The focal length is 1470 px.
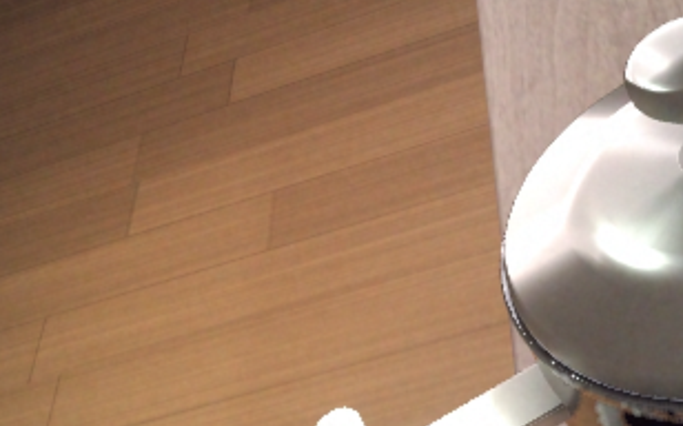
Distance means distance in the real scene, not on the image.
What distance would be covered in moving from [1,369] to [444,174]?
655 millimetres

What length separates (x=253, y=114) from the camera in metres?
2.21

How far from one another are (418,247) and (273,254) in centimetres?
21.5

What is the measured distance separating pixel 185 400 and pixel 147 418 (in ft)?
0.17

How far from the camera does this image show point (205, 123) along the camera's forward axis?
2254 mm

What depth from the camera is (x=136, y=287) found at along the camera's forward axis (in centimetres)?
201.3

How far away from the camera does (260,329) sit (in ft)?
6.04

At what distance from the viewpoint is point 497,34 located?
2.413 ft

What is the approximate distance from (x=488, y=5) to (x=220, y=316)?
1181 millimetres

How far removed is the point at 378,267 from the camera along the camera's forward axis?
1.83 metres

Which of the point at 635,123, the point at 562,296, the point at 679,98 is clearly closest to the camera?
the point at 679,98

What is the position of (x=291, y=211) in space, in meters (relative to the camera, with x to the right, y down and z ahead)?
(-0.067, -0.001, 1.995)

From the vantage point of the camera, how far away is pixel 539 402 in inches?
11.97

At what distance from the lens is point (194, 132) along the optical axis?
224.8cm

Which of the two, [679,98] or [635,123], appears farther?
[635,123]

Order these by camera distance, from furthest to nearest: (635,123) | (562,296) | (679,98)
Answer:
(635,123)
(562,296)
(679,98)

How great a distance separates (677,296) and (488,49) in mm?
466

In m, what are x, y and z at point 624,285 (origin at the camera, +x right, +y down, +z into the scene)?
(0.054, 0.014, 0.280)

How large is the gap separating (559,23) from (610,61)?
0.05 meters

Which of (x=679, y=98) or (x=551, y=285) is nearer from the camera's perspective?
(x=679, y=98)

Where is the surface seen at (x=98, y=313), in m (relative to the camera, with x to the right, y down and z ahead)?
(-0.329, 0.137, 2.004)

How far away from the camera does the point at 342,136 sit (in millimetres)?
2077
